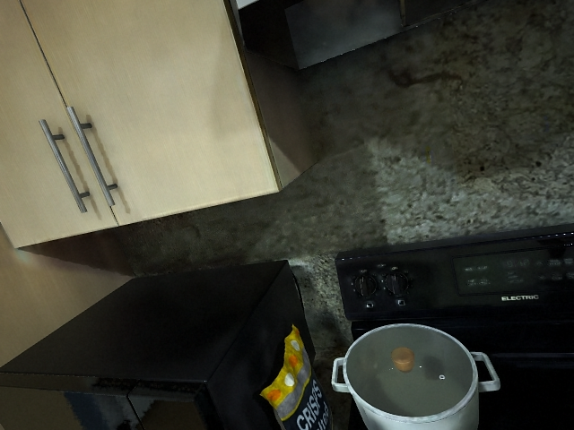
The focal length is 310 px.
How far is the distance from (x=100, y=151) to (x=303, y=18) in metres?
0.536

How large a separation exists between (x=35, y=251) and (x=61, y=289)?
138mm

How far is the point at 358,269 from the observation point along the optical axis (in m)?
0.759

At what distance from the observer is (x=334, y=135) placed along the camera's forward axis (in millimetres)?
767

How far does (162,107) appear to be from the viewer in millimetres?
552

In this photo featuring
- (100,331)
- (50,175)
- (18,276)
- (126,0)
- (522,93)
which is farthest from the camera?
(18,276)

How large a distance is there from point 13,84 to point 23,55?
7.5 cm

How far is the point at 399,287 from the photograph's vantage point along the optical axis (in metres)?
0.699

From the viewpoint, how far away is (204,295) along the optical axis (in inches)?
31.23

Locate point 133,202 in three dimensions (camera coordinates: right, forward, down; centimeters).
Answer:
(-32.6, 64.8, -2.8)

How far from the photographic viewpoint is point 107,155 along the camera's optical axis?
0.629 m

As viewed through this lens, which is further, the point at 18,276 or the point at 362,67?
the point at 18,276

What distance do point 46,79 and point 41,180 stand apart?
0.235 meters

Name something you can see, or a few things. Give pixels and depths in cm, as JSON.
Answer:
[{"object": "snack bag", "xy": [308, 405], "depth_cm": 59.0}, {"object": "range knob", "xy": [367, 288], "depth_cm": 72.7}]

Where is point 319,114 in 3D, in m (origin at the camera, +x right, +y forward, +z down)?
(0.082, 0.762, -0.252)

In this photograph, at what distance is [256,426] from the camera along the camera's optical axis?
1.935 feet

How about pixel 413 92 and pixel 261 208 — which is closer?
pixel 413 92

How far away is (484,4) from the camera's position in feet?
1.959
